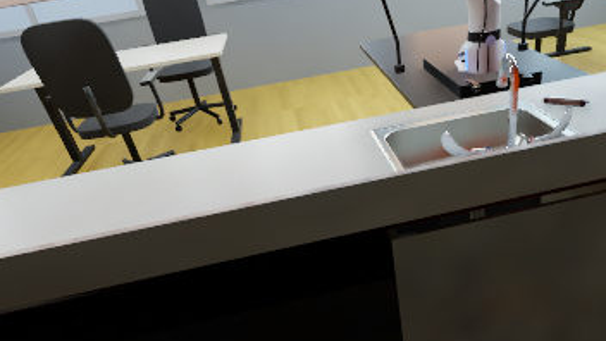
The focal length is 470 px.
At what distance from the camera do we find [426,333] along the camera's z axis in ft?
3.457

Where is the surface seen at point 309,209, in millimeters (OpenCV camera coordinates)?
(21, 78, 889)

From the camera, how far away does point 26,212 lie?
1.310m

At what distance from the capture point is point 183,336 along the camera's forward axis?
995 millimetres

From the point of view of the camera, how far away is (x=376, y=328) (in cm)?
103.2

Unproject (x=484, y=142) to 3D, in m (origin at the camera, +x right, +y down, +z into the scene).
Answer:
(0.560, -0.083, 1.367)

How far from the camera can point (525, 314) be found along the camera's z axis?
41.63 inches

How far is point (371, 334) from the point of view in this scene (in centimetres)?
104.0

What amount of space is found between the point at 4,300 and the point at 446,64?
158.3 cm

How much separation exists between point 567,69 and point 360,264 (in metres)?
1.210

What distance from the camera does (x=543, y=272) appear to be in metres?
1.006

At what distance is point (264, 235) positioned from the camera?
905 mm

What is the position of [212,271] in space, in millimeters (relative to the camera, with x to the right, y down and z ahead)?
(-204, 249, 1144)

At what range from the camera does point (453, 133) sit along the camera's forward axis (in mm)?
1361
